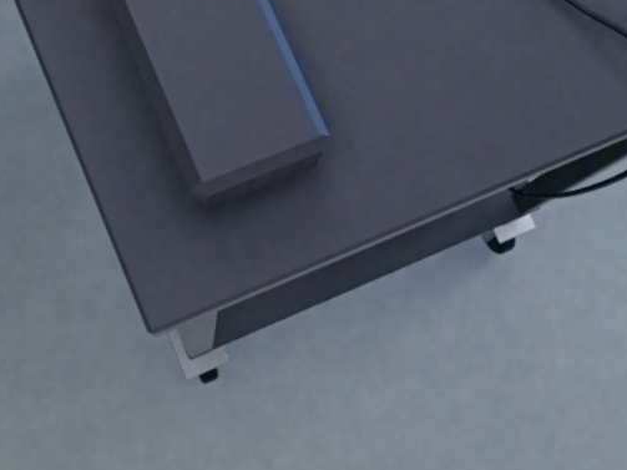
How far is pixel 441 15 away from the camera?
1.283 ft

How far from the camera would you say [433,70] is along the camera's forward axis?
38.5cm

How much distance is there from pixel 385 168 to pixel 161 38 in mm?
115

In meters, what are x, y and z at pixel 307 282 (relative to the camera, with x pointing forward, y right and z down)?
(0.924, -0.007, 0.053)

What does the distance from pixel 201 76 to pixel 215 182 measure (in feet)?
0.147

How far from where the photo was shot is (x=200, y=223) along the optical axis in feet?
1.171

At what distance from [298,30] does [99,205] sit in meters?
0.122

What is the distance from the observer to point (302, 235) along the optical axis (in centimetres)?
36.2

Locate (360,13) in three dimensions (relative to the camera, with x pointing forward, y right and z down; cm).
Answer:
(38.6, 2.2, -10.5)

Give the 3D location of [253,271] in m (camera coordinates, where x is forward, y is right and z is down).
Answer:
(0.356, -0.026, 0.016)

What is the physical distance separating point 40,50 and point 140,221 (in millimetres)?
91

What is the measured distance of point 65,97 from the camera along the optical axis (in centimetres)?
36.0

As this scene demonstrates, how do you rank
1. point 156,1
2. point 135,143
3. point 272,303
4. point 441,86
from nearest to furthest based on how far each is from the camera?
point 156,1 < point 135,143 < point 441,86 < point 272,303

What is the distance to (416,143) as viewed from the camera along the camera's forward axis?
1.237ft

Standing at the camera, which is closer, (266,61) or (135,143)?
(266,61)

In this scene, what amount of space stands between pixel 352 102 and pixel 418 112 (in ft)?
0.103

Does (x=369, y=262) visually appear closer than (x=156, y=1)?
No

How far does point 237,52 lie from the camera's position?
337 millimetres

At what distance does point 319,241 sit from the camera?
1.188 feet

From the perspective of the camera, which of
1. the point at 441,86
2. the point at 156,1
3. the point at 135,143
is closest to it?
the point at 156,1

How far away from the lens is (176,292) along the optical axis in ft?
1.148

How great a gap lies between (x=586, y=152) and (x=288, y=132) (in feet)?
0.506

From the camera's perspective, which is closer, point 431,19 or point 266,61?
point 266,61
